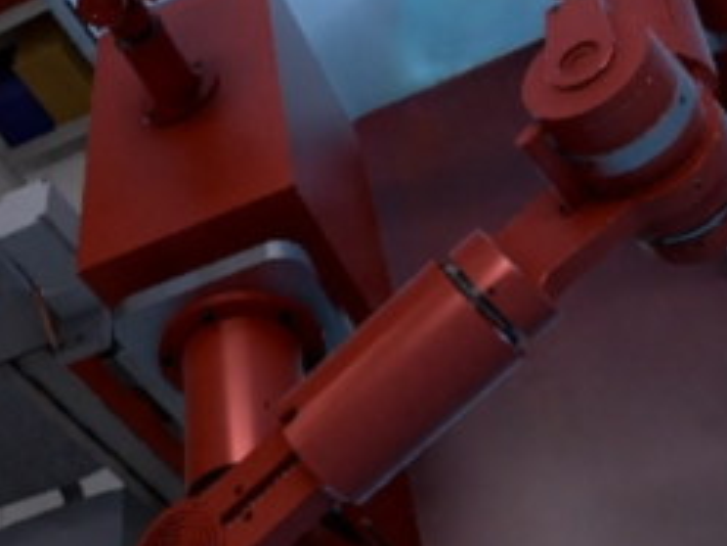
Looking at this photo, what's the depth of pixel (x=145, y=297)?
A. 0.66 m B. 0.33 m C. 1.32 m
A
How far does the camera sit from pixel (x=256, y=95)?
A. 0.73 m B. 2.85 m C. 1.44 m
A
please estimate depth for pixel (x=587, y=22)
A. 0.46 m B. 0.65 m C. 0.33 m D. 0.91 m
A
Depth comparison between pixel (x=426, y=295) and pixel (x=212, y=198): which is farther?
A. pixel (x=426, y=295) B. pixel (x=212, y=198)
B
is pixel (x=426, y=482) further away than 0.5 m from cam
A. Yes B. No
A
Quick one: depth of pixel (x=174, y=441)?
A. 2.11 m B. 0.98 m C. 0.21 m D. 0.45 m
B
